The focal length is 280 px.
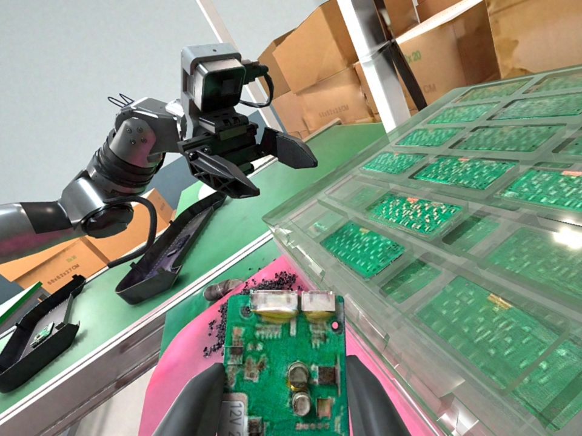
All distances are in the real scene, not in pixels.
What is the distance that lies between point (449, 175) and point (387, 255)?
0.131 metres

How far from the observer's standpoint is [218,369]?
104 mm

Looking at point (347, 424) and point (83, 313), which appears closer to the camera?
point (347, 424)

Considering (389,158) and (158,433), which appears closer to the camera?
(158,433)

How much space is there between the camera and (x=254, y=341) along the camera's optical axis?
110 millimetres

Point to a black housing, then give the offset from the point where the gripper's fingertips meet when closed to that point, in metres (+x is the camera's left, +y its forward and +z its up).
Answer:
(8, 374), offset (0.569, 0.476, -0.260)

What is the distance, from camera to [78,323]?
666 millimetres

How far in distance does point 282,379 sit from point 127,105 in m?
0.326

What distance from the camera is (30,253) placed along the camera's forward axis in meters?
0.345

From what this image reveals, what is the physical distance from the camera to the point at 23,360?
601 millimetres

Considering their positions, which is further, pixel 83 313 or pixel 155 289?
pixel 83 313

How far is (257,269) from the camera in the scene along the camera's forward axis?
1.626 ft

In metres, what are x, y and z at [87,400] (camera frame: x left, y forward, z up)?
(0.380, 0.541, -0.342)

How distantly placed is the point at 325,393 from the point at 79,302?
1.086 metres

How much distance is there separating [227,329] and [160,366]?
1.175 ft

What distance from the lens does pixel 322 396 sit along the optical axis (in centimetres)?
10.5

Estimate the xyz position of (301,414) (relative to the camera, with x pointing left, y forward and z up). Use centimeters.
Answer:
(-0.4, 9.7, -6.8)

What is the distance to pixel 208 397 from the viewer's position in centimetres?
9.1
